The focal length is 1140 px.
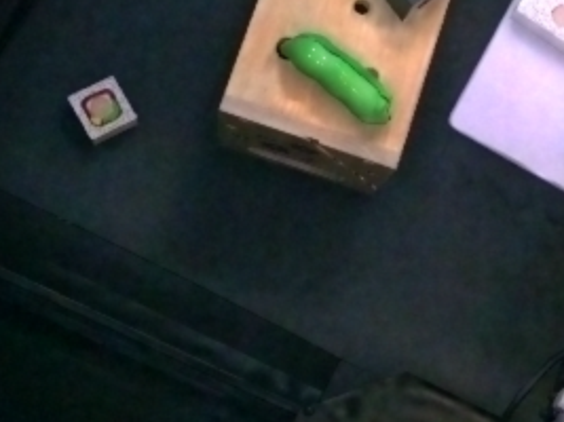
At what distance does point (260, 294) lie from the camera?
895 mm

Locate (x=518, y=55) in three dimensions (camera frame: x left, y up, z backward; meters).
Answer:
(-0.196, 0.130, -0.933)

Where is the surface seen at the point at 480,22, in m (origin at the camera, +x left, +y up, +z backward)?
(-0.165, 0.159, -0.941)

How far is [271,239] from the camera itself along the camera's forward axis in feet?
2.96

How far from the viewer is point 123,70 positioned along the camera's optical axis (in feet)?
3.00

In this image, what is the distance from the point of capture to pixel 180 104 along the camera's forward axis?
0.91 meters

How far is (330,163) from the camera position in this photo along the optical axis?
840mm

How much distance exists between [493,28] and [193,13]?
24.6 centimetres

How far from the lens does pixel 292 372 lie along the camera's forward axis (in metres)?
0.89

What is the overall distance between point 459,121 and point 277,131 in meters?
0.20

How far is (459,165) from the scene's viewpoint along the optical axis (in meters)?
0.92

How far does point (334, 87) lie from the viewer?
30.14 inches

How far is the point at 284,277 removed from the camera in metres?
0.90

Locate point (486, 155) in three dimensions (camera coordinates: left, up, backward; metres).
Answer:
(-0.167, 0.046, -0.924)

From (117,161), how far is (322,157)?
170 millimetres
